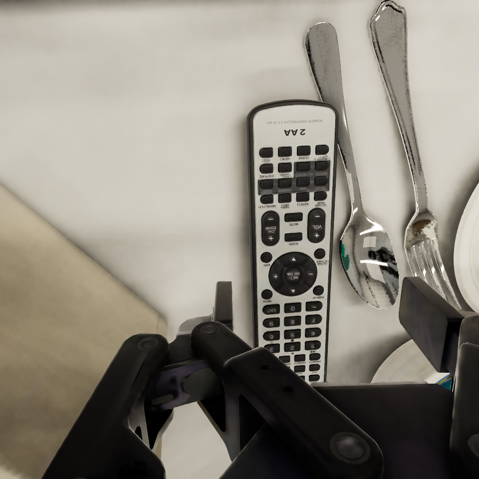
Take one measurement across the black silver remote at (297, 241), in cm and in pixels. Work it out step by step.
Physical size ~ 5.1 cm
Endpoints: (249, 241), (333, 241)
Size in the image = 333 - 249 = 84 px
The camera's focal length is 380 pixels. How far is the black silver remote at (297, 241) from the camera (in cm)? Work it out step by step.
Depth = focal length * physical size / size in the image = 380 * 5.1 / 84 = 23.1 cm
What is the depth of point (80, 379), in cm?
15.0
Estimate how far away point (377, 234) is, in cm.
25.1
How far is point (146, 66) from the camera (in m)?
0.203
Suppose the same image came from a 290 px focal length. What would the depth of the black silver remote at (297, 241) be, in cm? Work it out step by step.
Depth = focal length * physical size / size in the image = 290 * 5.1 / 84 = 17.6 cm
